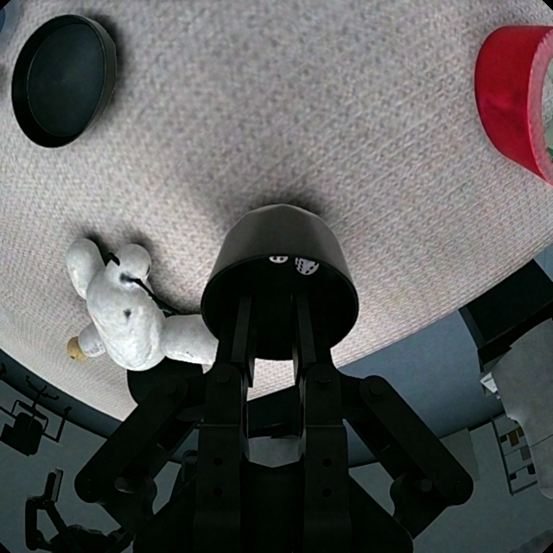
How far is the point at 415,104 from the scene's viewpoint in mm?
111

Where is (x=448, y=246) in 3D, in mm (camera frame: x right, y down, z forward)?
(133, -23, 173)

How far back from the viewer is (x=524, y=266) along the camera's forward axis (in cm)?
27.3

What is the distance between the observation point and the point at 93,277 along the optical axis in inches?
6.40

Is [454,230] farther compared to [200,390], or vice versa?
[454,230]

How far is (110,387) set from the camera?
368 millimetres

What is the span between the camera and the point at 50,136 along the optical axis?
10.8 cm

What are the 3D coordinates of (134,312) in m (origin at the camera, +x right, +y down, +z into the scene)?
(-0.100, 0.025, 0.167)

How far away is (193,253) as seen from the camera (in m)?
0.182

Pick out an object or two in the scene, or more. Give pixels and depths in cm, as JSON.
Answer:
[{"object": "black container", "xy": [58, 99], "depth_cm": 9.4}]

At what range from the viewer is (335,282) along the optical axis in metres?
0.150

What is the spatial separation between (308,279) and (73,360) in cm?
39.4

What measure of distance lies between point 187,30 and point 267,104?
61 millimetres

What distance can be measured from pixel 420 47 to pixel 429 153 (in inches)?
2.54

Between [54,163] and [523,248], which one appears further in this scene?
[523,248]

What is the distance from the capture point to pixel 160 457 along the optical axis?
7.4 centimetres

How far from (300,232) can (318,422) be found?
2.98 inches

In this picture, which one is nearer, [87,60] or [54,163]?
[87,60]
